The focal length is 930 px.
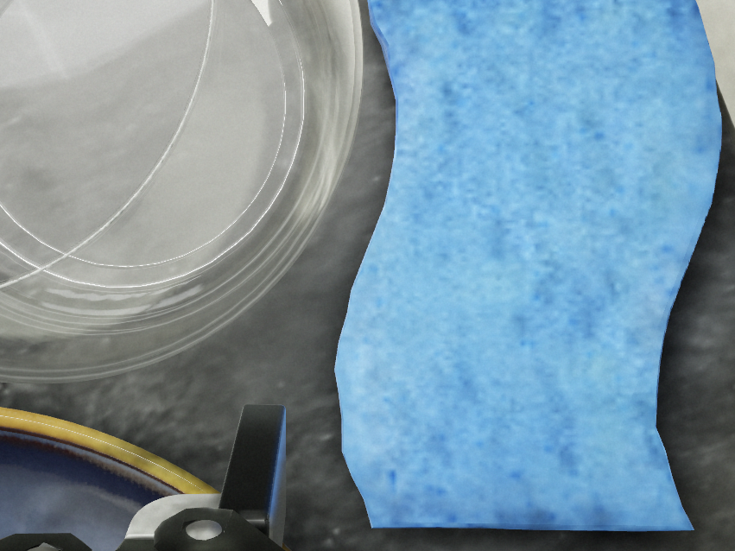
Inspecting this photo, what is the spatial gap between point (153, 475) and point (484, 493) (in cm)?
7.1

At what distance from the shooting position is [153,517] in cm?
12.6

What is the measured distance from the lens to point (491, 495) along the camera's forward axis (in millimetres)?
199

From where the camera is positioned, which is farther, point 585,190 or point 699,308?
point 699,308

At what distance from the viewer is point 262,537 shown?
0.11 meters

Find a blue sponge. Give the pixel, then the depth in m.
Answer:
(497, 409), 0.199 m

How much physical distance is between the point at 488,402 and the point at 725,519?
0.230 feet

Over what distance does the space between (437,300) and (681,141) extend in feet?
0.20

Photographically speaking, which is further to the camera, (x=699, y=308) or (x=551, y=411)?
(x=699, y=308)

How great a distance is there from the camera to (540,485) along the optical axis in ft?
0.65

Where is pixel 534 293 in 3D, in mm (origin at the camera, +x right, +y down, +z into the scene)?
(35, 4, 198)

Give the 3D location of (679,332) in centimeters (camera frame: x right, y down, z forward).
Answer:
(7.4, 1.3, 22.2)

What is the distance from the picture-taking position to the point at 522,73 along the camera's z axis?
198 mm

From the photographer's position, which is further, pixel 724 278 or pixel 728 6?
pixel 728 6

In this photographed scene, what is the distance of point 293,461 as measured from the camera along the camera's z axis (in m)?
0.23

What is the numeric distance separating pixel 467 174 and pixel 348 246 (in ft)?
0.13

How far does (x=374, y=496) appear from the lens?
201mm

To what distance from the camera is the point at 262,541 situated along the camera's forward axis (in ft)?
0.36
